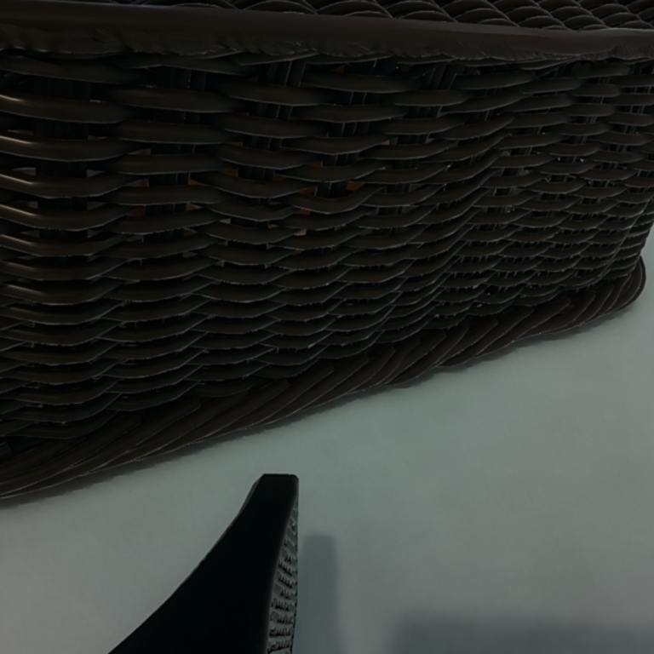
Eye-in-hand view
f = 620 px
Need to know how much deeper pixel (501, 324) is than pixel (507, 548). In cm, please. Tell me briefly. Answer: About 4.0 cm further away.
What distance separates pixel (593, 395) from the camera? In cm, please. Tell me briefly. Answer: Maybe 22.7 cm.
I want to know how far pixel (132, 470) is from the camera. In cm, please. Tell me briefly. Answer: 15.8 cm or so.
